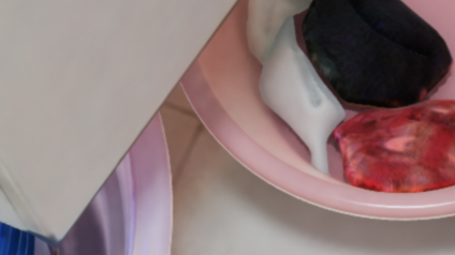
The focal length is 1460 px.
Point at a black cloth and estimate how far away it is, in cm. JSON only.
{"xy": [342, 23], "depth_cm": 103.0}
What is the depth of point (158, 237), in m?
0.837
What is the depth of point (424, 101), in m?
1.022
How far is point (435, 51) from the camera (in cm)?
102.3
